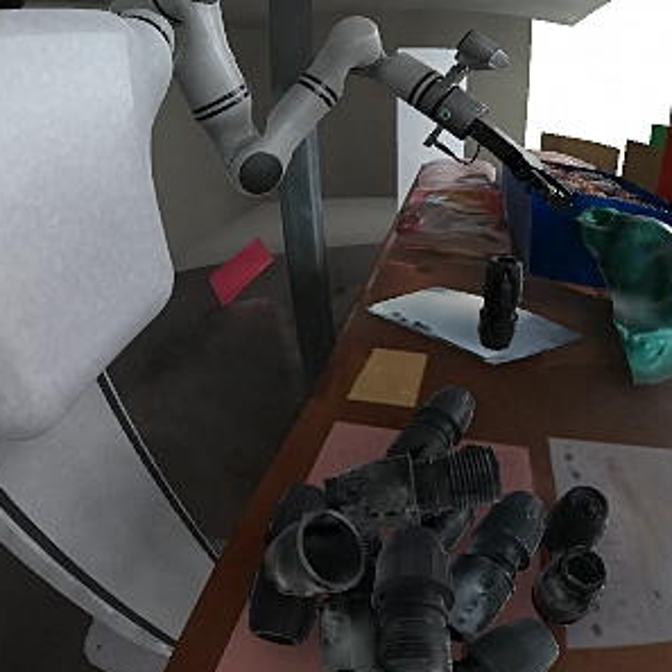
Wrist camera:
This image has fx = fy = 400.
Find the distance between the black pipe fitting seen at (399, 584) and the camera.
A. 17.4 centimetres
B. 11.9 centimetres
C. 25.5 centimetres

A

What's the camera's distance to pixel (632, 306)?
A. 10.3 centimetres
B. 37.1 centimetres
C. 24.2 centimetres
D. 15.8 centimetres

B

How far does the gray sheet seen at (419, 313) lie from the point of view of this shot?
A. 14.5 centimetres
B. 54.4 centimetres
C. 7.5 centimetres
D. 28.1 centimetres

B

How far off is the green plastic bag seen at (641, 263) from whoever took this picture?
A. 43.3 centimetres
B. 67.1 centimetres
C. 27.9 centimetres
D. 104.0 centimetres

A

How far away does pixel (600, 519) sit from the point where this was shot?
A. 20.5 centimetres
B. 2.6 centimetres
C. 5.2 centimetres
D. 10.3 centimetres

A

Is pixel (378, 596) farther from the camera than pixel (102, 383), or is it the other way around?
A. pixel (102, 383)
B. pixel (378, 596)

A

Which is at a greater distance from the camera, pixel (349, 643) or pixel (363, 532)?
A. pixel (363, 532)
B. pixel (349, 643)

A

